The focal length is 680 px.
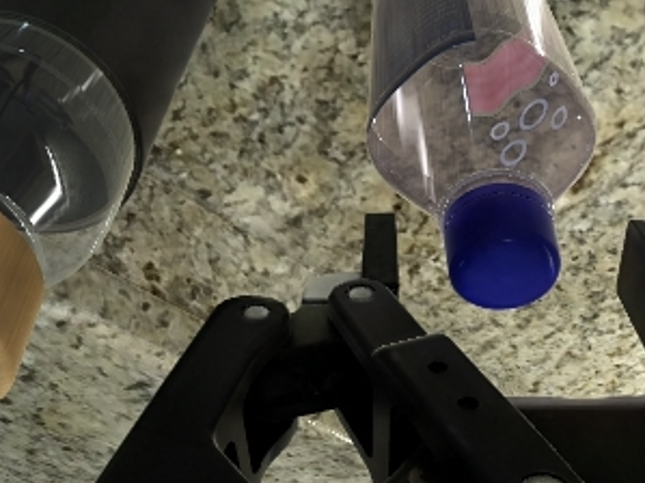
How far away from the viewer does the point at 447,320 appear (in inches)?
18.21

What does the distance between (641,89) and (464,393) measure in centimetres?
28.9

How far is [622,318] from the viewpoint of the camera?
44.8 cm

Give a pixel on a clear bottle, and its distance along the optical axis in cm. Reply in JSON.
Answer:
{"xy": [484, 80], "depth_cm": 17.6}

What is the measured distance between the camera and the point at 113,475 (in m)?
0.082

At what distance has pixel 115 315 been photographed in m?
0.308

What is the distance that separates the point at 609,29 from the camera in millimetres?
297

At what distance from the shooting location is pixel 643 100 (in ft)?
1.057

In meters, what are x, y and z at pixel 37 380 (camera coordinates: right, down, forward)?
(-0.153, 0.071, 0.336)

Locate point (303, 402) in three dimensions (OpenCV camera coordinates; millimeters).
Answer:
(-4, 29, 122)

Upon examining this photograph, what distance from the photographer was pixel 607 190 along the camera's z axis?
36.8 centimetres

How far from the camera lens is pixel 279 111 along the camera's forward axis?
0.349m
